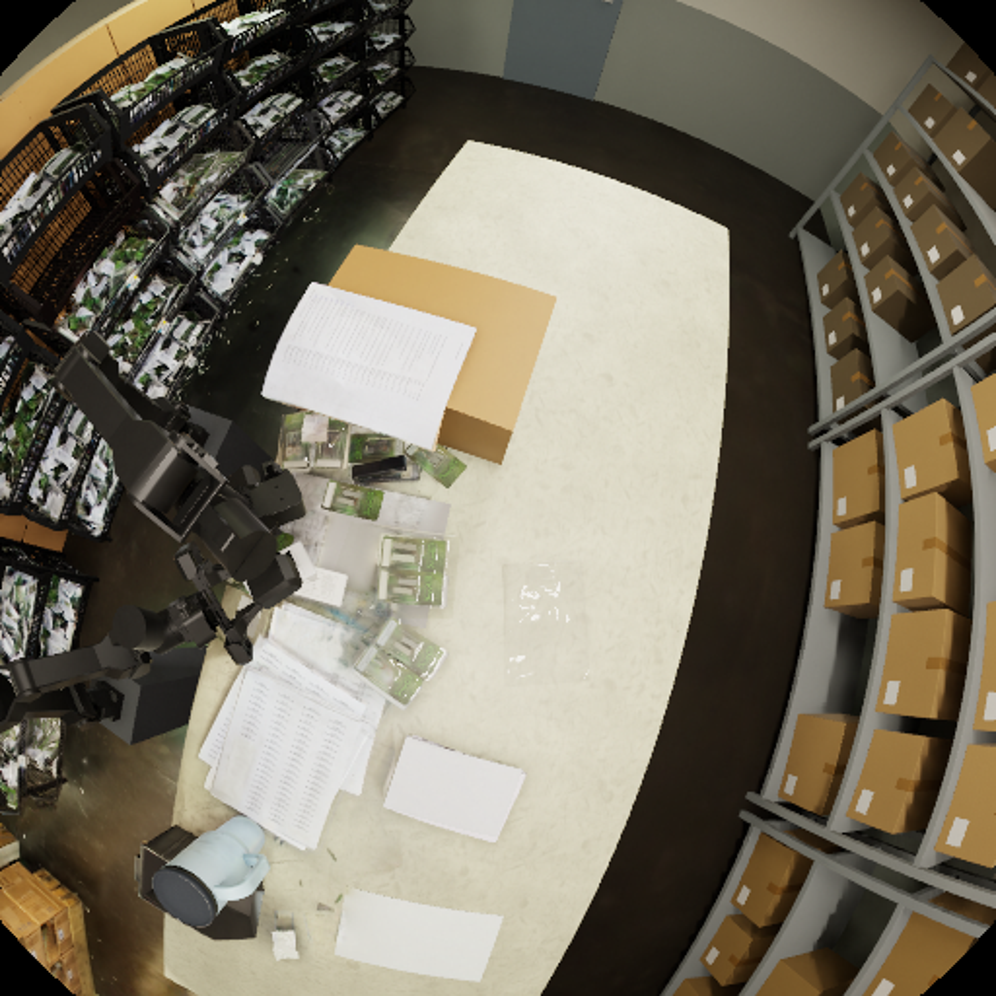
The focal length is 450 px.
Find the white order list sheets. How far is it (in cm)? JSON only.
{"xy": [345, 356], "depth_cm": 64.1}
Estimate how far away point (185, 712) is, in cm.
80.0
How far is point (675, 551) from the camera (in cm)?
79.2
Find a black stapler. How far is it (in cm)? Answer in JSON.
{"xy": [360, 475], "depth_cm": 73.7}
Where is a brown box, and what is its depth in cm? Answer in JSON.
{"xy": [475, 415], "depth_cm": 64.5}
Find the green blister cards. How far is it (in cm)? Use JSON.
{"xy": [380, 561], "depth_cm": 69.8}
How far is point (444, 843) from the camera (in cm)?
62.0
